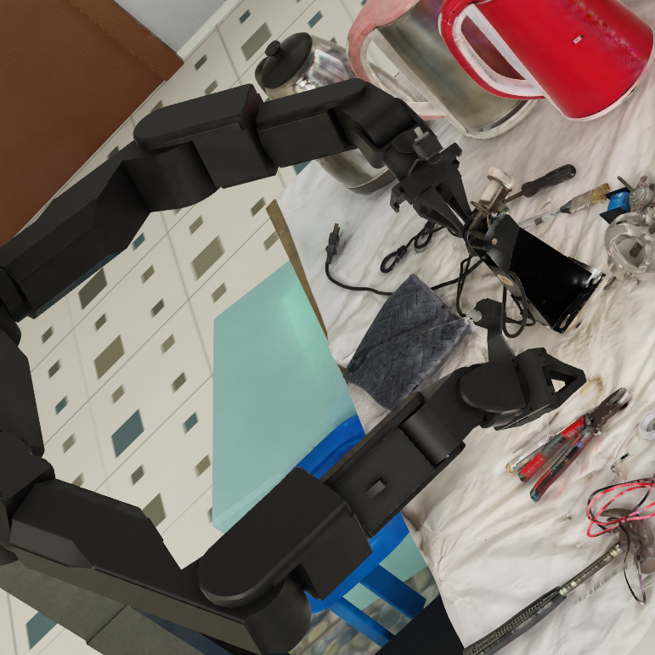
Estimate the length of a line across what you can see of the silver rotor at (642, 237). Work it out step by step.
Physical span ≈ 8.7 cm
Opposite edges: (641, 212), (645, 280)
Apparent span = √((645 − 641)² + (280 − 212)²) = 68 px
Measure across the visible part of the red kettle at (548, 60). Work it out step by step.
Physical span ≈ 26.2 cm
Opposite edges: (456, 60), (653, 60)
Apparent span = 653 − 456 = 197 px
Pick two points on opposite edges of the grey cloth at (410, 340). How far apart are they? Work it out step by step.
Physical span ≈ 15.8 cm
Opposite edges: (368, 393), (442, 301)
Apparent span = √((442 − 368)² + (393 − 301)²) = 118 px
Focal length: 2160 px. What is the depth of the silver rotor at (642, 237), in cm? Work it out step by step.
Distance from the camera = focal length × physical span / apparent span = 2160 × 8.7 / 68 = 276.4 cm
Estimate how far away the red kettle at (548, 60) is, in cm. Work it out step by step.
Distance from the camera = focal length × physical span / apparent span = 2160 × 26.2 / 197 = 287.3 cm
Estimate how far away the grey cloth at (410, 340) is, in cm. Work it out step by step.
Distance from the camera = focal length × physical span / apparent span = 2160 × 15.8 / 118 = 289.2 cm
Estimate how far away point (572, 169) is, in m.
2.861
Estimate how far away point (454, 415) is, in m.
2.291
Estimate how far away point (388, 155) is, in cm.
268.8
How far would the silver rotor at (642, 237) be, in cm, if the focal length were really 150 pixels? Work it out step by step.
Distance from the camera = focal length × physical span / apparent span = 150 × 8.7 / 68 = 19.2 cm
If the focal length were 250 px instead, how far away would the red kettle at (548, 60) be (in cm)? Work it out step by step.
Distance from the camera = focal length × physical span / apparent span = 250 × 26.2 / 197 = 33.2 cm
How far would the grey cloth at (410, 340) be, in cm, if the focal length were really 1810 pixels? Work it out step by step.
Distance from the camera = focal length × physical span / apparent span = 1810 × 15.8 / 118 = 242.4 cm
